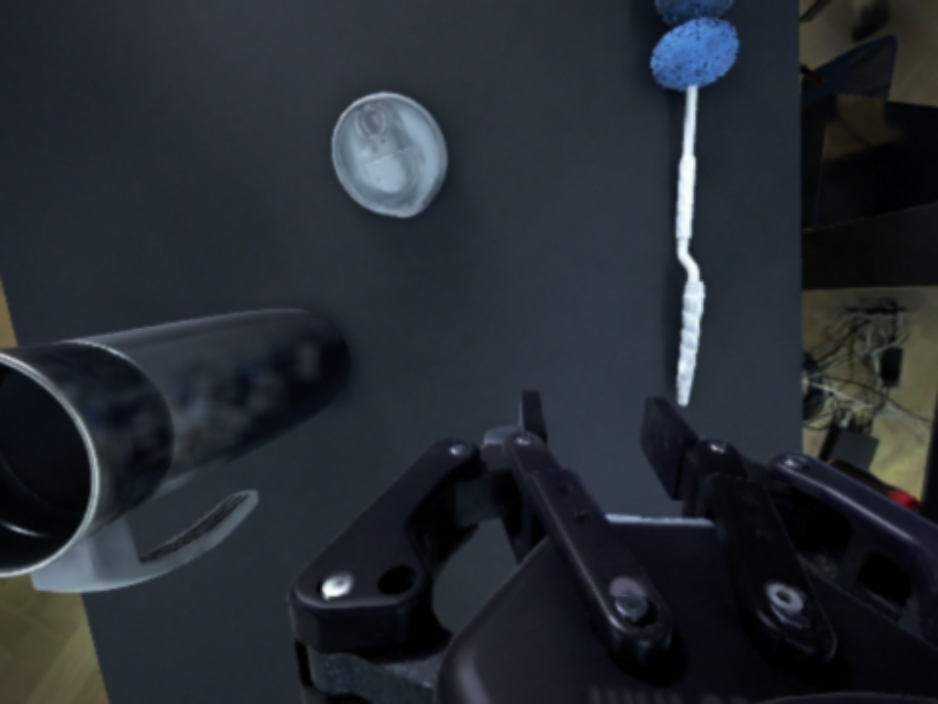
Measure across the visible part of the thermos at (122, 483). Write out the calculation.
True span: about 10.8 cm
Endpoints: (105, 334), (134, 584)
Span in pixels = sqrt((134 - 105)^2 + (584 - 334)^2) = 252 px
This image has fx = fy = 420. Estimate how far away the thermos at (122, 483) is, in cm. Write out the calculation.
Distance = focal length * true span / span in pixels = 420 * 10.8 / 252 = 18.0 cm
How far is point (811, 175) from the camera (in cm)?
73.9
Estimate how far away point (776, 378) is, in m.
0.380
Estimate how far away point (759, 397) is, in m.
0.382
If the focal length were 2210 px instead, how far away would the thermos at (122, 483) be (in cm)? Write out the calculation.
Distance = focal length * true span / span in pixels = 2210 * 10.8 / 252 = 94.7 cm
